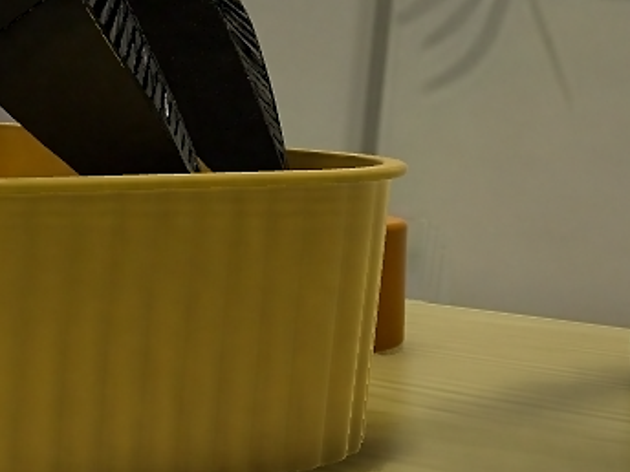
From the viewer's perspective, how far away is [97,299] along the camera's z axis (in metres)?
0.338

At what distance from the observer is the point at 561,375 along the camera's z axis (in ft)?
1.641

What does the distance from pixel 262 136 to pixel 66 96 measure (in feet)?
0.289

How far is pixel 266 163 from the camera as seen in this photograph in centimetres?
42.9

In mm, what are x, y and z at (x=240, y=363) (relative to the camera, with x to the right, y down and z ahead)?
(-14, 25, 361)

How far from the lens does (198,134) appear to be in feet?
1.420

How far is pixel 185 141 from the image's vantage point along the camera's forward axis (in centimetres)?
36.4

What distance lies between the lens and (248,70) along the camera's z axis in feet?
1.420

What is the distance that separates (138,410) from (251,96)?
0.345 feet

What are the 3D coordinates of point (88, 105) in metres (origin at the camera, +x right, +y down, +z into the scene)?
(-0.043, -0.025, 0.349)

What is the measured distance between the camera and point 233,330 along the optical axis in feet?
1.179

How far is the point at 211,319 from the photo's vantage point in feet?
1.165

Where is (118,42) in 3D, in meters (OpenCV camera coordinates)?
(-0.037, -0.037, 0.351)

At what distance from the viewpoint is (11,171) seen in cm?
54.7

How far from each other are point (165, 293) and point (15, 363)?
0.033m

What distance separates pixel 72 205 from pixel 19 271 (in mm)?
15

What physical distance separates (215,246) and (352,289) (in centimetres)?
3.9
